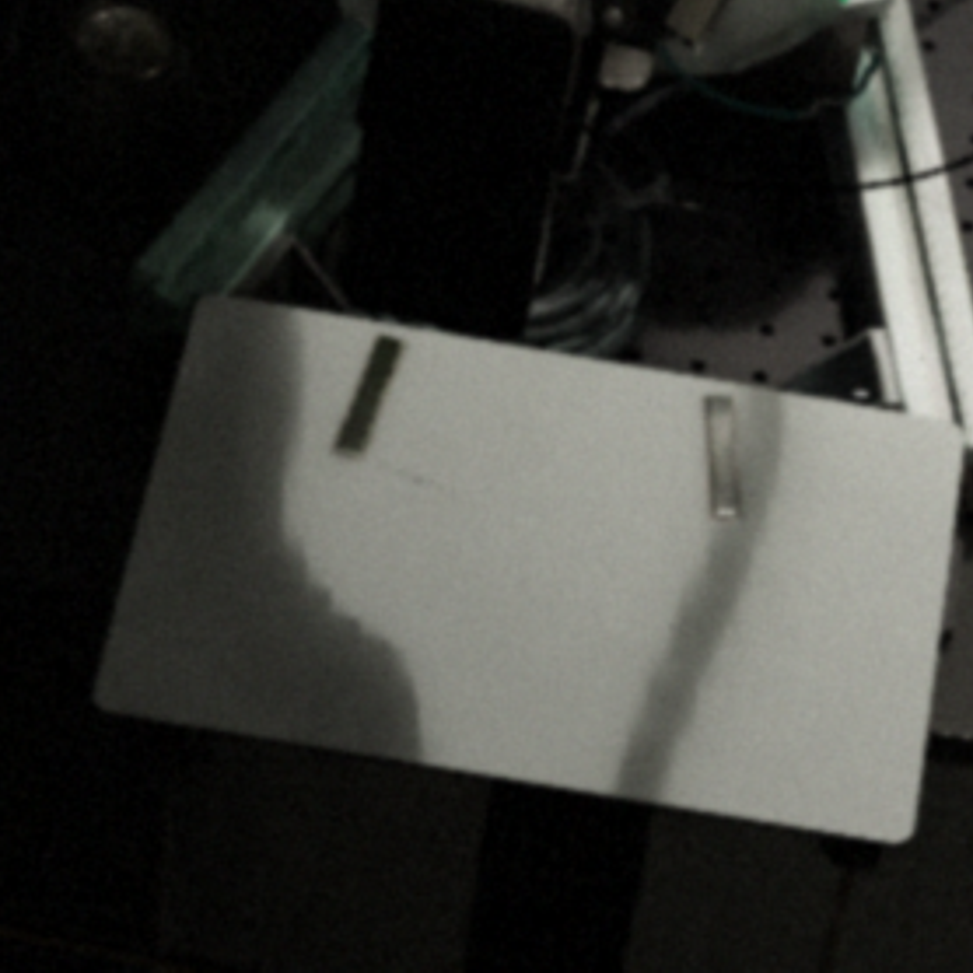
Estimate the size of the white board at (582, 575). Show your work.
True size ~ 30.1 cm
Opposite edges: (143, 502), (941, 636)
Size in the image = sqrt((941 - 143)**2 + (636 - 502)**2) = 809 px
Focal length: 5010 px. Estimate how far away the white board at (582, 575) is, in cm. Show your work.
Distance from the camera = focal length * true size / size in the image = 5010 * 30.1 / 809 = 186.4 cm
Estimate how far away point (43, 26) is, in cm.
208.5
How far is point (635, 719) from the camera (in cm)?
183.6
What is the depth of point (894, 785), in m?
1.84
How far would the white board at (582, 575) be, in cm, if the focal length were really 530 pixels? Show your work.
Distance from the camera = focal length * true size / size in the image = 530 * 30.1 / 809 = 19.7 cm
